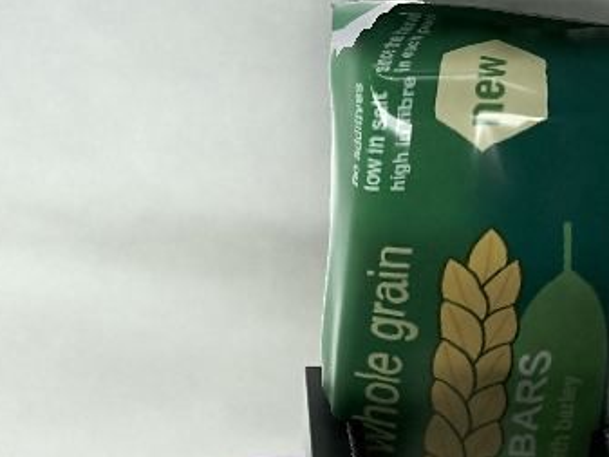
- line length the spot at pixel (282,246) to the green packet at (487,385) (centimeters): 7.3
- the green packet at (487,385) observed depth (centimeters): 14.5
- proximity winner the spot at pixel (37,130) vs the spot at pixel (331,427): spot at pixel (331,427)
